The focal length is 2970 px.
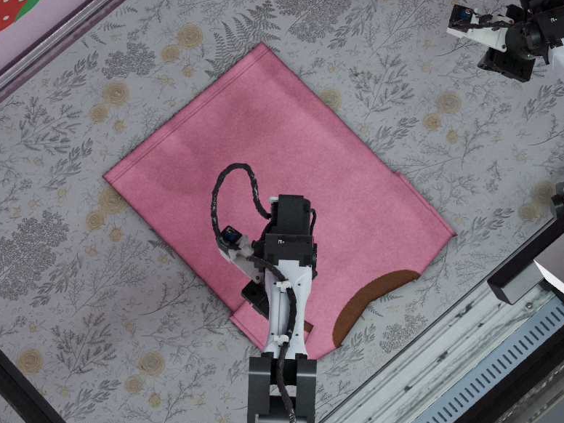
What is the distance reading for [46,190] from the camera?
14.790 ft

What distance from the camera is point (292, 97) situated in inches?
179.29

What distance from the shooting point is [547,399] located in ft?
11.124

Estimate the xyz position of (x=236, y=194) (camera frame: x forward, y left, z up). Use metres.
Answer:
(4.504, 0.069, 0.026)

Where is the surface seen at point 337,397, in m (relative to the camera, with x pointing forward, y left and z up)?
(4.411, -0.083, -0.276)

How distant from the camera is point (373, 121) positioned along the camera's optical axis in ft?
14.924

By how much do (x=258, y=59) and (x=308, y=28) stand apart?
9.5 centimetres

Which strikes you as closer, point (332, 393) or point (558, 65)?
point (558, 65)

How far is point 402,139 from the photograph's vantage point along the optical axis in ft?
14.894

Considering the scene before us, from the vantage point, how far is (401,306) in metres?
4.456

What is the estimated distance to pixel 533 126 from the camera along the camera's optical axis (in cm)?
454.9

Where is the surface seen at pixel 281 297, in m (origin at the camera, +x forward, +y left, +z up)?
(4.033, 0.000, -0.117)

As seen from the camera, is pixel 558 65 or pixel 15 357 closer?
pixel 558 65

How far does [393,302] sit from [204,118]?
1.341 ft

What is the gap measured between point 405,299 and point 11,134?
654 mm

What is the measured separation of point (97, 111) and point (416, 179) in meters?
0.500

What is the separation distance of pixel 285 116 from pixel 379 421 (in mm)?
499

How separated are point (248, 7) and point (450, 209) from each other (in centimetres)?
45.1

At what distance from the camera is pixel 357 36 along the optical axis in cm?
459.2

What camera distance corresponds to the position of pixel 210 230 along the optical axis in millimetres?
4485
